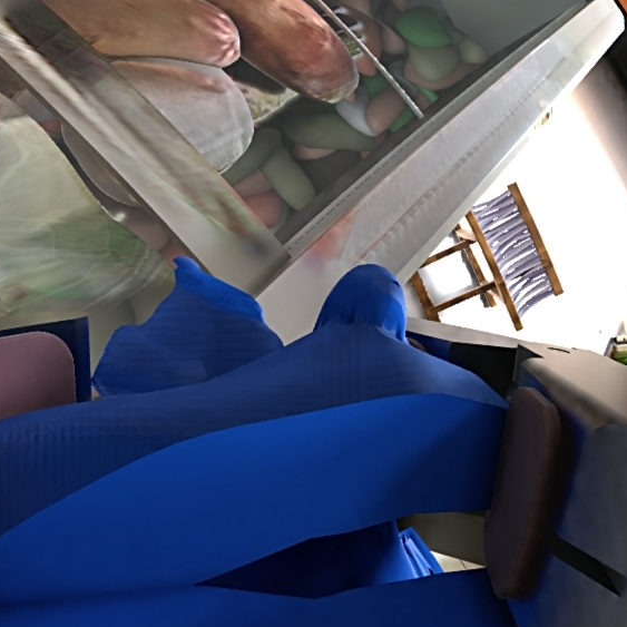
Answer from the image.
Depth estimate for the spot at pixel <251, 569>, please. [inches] about 3.5 in
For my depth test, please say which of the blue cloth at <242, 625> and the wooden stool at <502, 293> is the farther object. the wooden stool
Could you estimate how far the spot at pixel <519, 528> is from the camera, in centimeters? about 7.1 cm
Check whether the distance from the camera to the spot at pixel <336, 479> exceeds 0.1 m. no
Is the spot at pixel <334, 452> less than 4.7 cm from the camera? no
